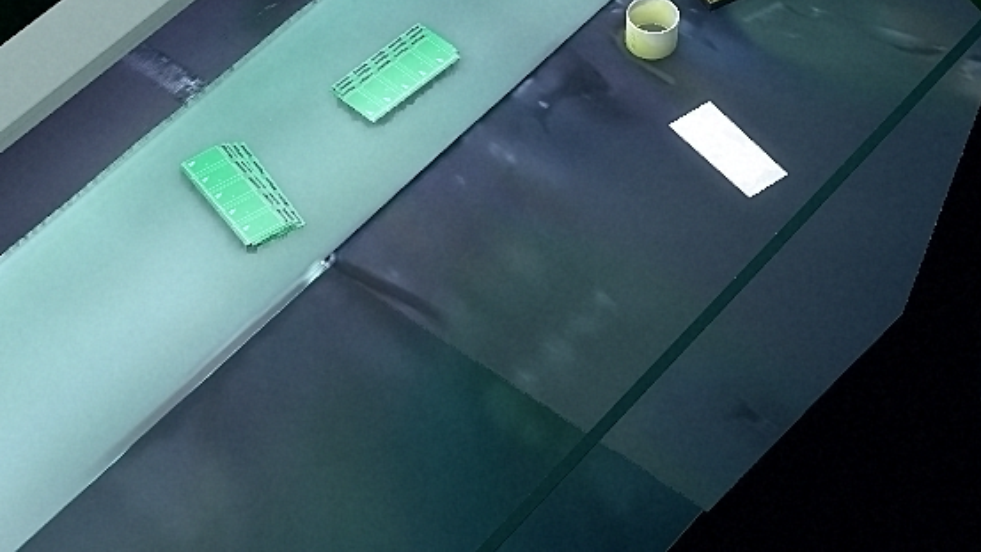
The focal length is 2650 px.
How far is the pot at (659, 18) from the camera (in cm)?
415.7
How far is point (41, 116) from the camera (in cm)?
270.1
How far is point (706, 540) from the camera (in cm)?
442.0
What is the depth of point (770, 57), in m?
4.194
